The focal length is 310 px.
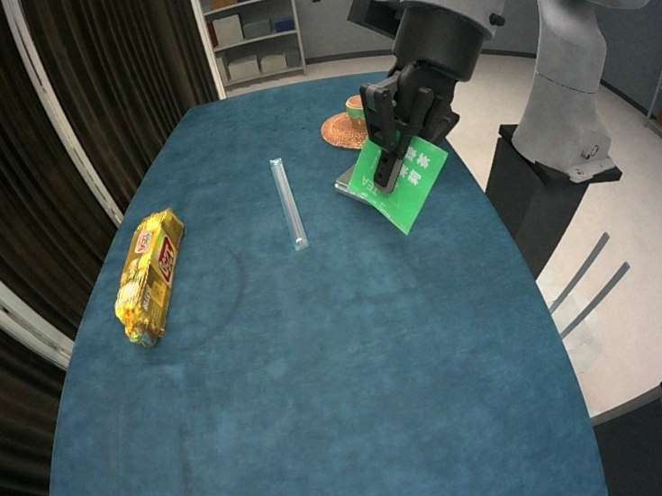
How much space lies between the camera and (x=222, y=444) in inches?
9.08

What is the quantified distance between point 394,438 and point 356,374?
70 mm

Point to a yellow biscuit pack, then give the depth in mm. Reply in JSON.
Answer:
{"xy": [158, 264], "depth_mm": 338}

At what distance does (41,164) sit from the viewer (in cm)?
41.2

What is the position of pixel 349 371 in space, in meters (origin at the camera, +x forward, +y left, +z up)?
(0.268, -0.017, -0.113)

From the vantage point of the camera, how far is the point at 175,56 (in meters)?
0.695

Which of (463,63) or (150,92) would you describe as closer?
(463,63)

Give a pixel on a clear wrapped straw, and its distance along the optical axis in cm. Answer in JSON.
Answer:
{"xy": [299, 229], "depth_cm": 37.9}

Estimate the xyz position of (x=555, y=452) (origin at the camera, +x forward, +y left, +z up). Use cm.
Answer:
(18.0, -19.9, -18.2)

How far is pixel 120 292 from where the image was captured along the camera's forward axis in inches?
11.99

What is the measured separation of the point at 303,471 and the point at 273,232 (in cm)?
28.2

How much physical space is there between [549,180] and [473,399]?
1.156 feet

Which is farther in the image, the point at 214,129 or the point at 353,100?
the point at 214,129

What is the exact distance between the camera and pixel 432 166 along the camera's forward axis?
0.256 meters

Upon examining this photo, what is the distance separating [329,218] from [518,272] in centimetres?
24.5

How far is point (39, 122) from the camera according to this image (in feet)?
1.334

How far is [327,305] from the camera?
0.317 meters

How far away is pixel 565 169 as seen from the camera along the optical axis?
38.4cm

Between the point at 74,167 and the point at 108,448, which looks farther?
the point at 74,167
